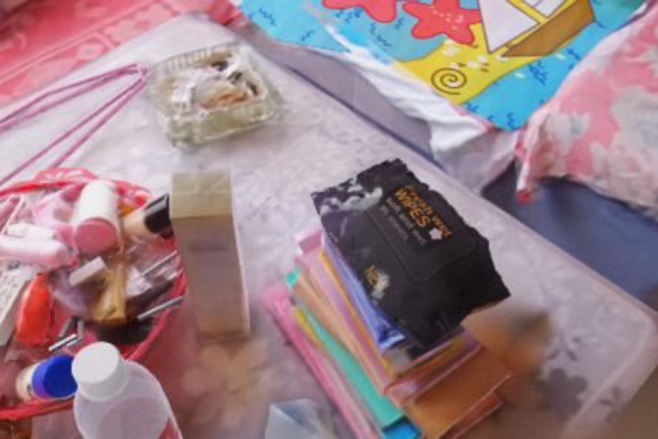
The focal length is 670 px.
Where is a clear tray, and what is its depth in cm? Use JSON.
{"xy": [218, 78], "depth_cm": 92.5}
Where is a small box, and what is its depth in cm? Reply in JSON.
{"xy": [209, 250], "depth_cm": 57.4}
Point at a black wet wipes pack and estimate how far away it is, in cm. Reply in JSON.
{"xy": [372, 220], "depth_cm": 59.4}
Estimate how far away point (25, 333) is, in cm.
57.0
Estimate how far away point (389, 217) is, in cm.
59.1
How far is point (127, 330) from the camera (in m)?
0.61
